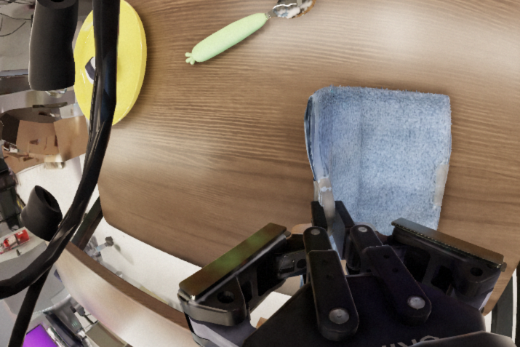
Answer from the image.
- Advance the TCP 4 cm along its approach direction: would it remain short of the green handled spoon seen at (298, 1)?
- yes
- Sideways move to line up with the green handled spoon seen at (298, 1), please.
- I'd say 0.6 in left.
